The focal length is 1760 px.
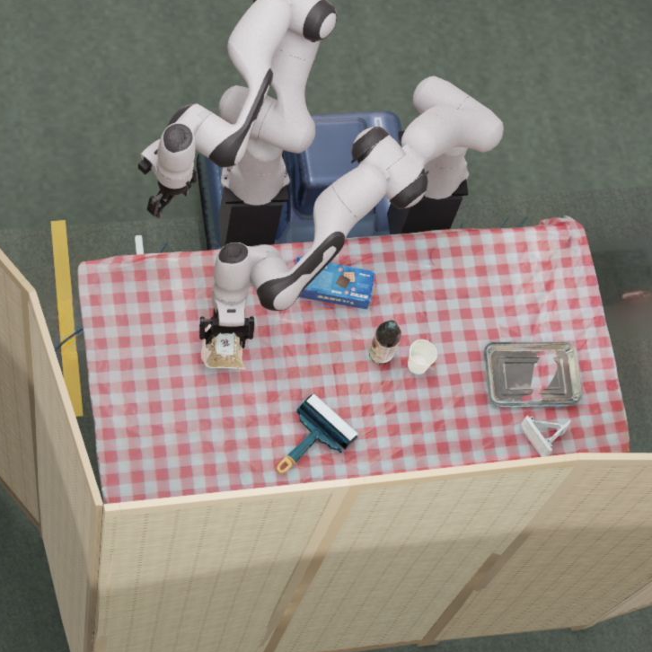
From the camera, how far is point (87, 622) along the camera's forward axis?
13.415ft

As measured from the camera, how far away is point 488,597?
4580 mm

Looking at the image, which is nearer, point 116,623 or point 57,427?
point 57,427

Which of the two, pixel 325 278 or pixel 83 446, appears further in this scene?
pixel 325 278

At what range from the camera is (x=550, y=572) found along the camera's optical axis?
4.397 metres

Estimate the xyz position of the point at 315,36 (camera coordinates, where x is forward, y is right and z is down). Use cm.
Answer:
(423.8, -2.5, -69.7)

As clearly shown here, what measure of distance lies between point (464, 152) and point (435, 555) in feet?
3.785

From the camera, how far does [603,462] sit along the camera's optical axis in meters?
3.551

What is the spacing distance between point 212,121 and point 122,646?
1.284 metres

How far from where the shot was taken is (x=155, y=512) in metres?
3.413

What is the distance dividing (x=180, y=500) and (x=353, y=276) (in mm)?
1395

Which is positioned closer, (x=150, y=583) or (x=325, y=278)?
(x=150, y=583)

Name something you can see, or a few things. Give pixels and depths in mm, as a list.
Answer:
- dark brown bottle (379, 343): 4499 mm
- white triangular bracket (542, 450): 4535 mm
- white paper cup (420, 355): 4633 mm
- metal tray (503, 381): 4638 mm

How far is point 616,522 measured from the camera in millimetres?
3993

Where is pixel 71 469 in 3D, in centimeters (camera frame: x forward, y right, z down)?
(367.3, -53.1, 29.9)

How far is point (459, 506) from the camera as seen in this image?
12.181 ft

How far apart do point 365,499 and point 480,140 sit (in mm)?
1283

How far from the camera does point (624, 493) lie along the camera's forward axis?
12.392ft
